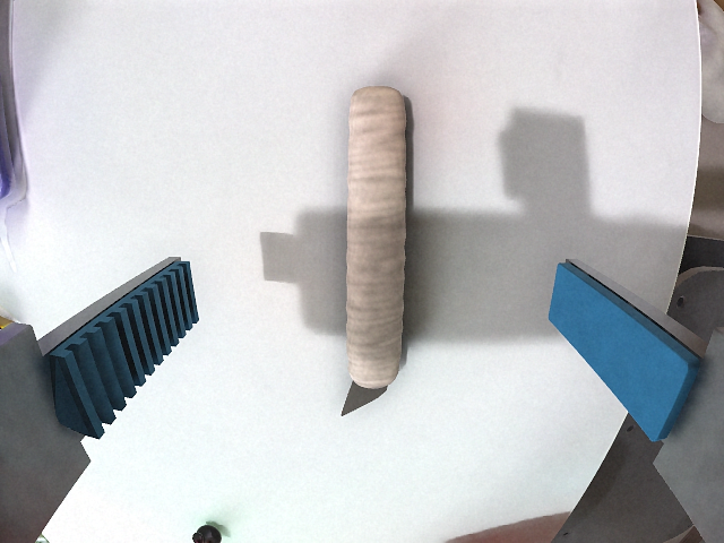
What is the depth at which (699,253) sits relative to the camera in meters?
0.361

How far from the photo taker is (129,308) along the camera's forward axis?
6.0cm

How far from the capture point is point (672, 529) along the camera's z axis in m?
0.383

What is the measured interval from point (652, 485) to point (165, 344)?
55.2 centimetres

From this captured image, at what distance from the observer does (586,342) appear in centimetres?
6.9

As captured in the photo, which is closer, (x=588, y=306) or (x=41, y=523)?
(x=41, y=523)

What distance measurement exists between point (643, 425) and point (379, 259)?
81mm

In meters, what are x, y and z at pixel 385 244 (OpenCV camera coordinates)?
(0.007, -0.008, 0.108)

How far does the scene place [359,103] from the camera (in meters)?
0.097

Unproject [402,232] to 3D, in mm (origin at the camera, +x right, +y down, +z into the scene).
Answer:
(12, -12, 110)

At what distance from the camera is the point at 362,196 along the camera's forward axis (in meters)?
0.105

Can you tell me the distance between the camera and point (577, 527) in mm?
342

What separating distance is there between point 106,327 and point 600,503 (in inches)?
20.01

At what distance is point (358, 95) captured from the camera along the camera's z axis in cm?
9.6

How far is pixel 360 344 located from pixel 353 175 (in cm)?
5.4

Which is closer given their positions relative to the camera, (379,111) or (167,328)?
(167,328)

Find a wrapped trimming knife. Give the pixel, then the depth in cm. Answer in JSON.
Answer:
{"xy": [381, 317], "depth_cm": 11.6}

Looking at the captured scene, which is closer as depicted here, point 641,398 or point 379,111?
point 641,398
